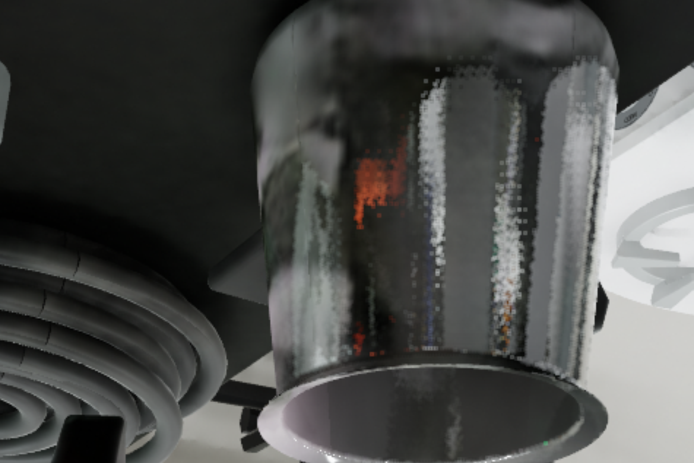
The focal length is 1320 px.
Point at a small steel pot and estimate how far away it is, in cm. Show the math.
Position in the image: (409, 104)
Edge pixels: (261, 220), (604, 220)
Apparent size = 604 − 261 = 343 px
Actual size ≈ 5.3 cm
Depth = focal length × actual size ÷ apparent size = 1320 × 5.3 ÷ 343 = 20.4 cm
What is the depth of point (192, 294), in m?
0.326
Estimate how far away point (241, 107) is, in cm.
25.1
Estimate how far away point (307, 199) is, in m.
0.203
